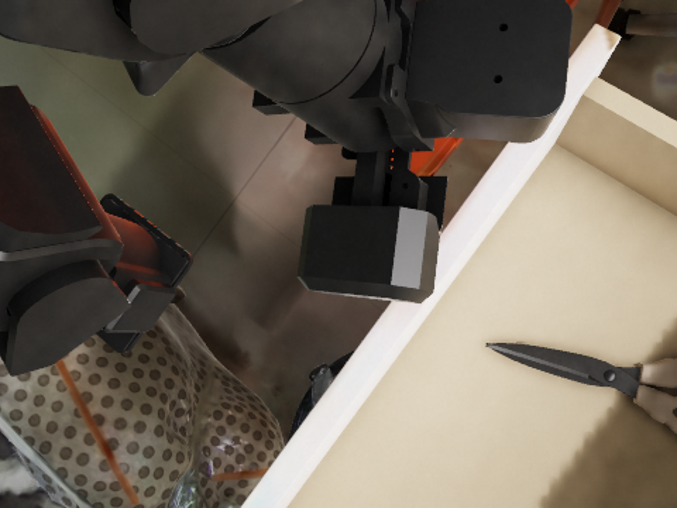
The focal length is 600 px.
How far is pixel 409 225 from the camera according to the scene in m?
0.257

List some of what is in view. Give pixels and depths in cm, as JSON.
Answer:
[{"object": "scissors", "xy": [626, 384], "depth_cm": 39.2}]

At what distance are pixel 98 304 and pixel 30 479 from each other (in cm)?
49.4

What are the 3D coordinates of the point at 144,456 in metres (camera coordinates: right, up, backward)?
(-0.212, -0.221, -0.651)

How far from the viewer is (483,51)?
8.93 inches

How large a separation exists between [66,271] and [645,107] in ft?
0.981

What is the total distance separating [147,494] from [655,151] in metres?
0.591

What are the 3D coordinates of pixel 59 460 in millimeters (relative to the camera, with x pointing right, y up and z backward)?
(-294, -218, -625)

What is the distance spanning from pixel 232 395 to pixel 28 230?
2.243 ft

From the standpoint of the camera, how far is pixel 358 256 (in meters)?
0.262

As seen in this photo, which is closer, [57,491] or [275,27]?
[275,27]

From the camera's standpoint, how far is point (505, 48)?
0.740 feet

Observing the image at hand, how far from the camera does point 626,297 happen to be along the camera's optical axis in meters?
0.404

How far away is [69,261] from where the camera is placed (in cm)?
20.3

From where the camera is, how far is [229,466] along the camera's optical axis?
759 millimetres

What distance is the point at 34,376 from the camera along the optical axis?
0.649 metres

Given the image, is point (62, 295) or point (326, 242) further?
point (326, 242)

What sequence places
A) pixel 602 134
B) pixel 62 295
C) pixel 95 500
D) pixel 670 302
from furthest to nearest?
pixel 95 500, pixel 670 302, pixel 602 134, pixel 62 295
